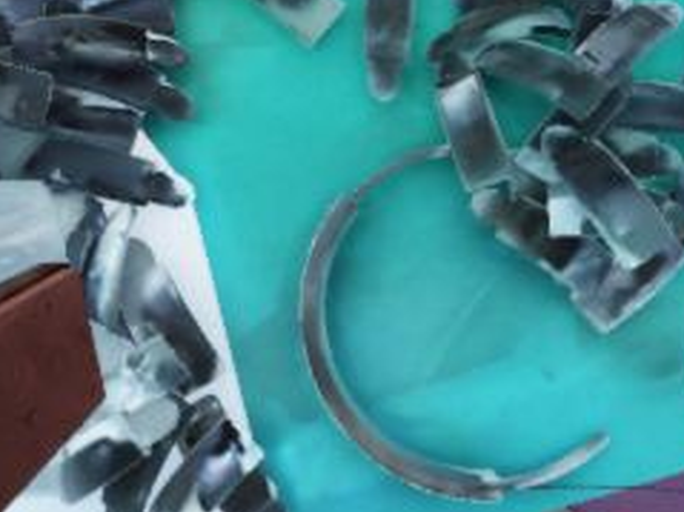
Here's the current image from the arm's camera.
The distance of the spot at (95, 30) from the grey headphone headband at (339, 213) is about 0.15 m.
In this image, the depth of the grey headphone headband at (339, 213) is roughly 0.26 m.
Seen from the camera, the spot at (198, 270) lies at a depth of 0.28 m.
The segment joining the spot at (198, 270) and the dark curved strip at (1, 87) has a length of 0.12 m.
